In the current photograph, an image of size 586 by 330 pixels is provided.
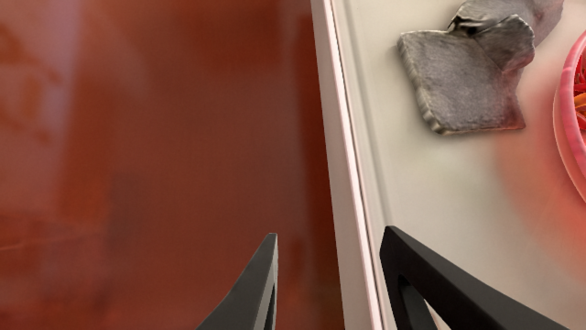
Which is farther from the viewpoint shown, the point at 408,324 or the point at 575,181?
the point at 575,181

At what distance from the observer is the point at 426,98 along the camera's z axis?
28.6 centimetres

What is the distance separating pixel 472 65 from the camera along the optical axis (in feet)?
0.973

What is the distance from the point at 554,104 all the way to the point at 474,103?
0.084m

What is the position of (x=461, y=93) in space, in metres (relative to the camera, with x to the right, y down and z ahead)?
(0.200, -0.084, 0.286)

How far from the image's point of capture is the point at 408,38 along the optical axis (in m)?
0.308

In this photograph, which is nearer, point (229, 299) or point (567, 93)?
point (229, 299)

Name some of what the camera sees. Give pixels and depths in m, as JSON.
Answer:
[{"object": "grey cloth", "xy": [493, 36], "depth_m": 0.293}]

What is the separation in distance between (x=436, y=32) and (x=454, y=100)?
0.320ft

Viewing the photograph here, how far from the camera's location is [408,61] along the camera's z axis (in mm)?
303

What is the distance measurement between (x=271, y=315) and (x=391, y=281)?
0.125 ft

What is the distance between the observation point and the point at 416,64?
0.981ft

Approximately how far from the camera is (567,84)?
250 millimetres

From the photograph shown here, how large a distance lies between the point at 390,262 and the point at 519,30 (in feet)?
1.190

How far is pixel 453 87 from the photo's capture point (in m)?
0.289

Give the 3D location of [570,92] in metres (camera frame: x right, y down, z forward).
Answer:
(0.284, -0.074, 0.247)

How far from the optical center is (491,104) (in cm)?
28.6

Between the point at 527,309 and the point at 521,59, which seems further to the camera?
the point at 521,59
